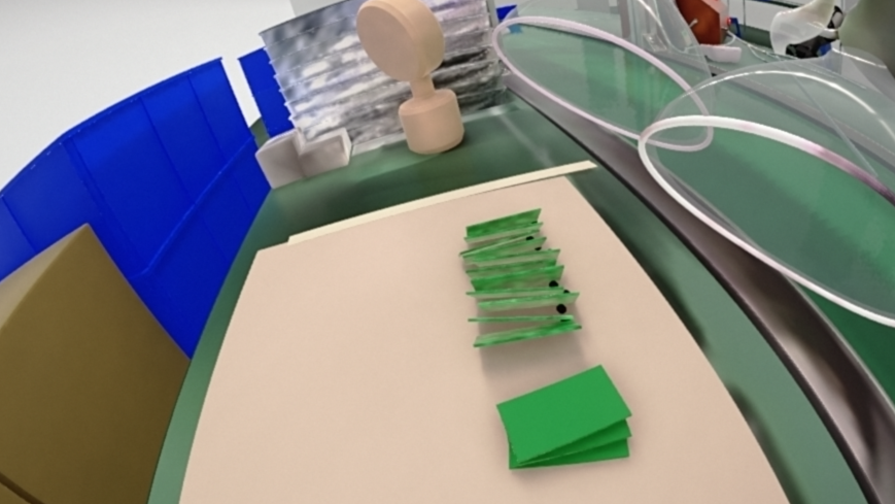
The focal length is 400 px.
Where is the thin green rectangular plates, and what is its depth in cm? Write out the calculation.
Position in the image: (501, 278)
Endpoints: (470, 281), (557, 259)
Span in the image = sqrt((557 - 470)**2 + (281 - 259)**2) = 90 px
Actual span ~ 5.0 cm
Depth = focal length * actual span / span in the image = 400 * 5.0 / 90 = 22.2 cm
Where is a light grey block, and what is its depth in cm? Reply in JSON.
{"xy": [275, 161], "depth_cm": 46.9}
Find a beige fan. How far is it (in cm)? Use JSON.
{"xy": [393, 46], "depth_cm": 37.3}
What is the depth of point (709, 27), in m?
0.62
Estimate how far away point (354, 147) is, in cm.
53.3
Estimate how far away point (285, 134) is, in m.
0.49
